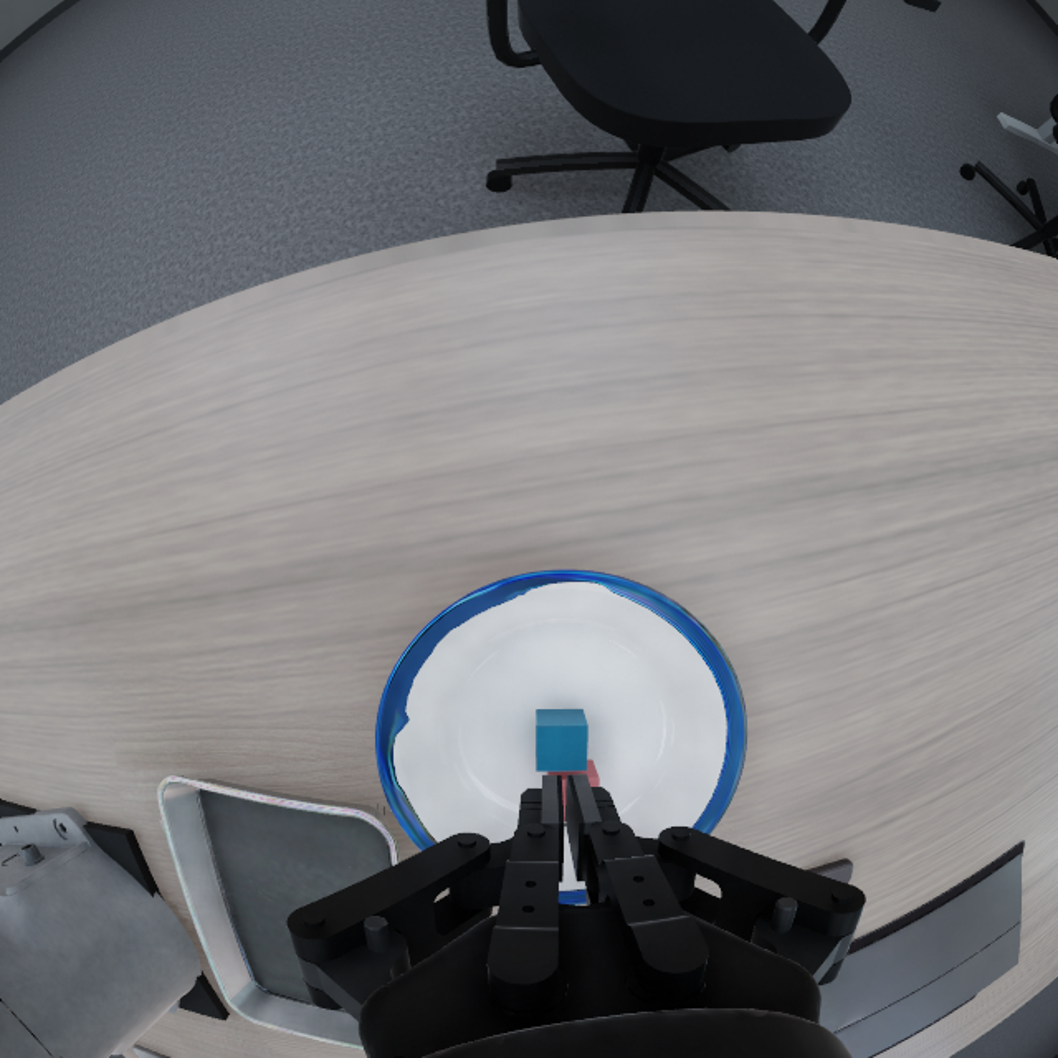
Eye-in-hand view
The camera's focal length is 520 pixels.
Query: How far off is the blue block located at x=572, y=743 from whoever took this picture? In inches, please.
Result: 7.5
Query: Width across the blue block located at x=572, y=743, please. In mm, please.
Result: 20
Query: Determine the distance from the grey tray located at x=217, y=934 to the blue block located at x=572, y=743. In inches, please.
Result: 10.0
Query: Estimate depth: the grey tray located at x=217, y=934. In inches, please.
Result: 7.9
